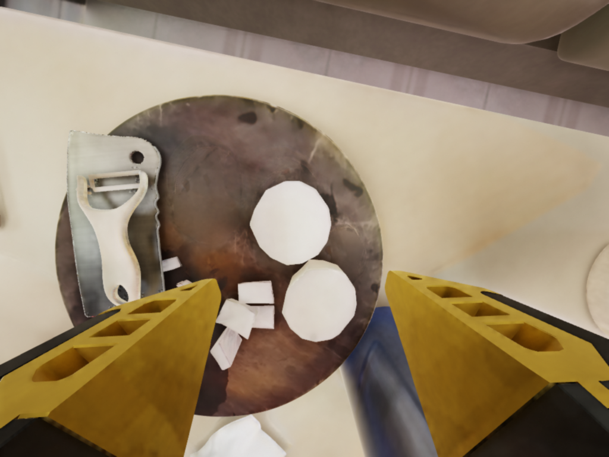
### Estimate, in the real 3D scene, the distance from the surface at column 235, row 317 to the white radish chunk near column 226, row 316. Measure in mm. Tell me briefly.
Approximately 8 mm.

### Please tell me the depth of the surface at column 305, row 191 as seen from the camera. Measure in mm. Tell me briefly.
Its depth is about 136 mm.

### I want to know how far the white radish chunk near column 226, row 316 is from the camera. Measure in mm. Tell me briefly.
Looks like 163 mm.

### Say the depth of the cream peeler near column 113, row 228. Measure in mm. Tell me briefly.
Its depth is about 148 mm.

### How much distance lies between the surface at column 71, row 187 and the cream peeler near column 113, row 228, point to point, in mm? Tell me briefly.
That's roughly 74 mm.

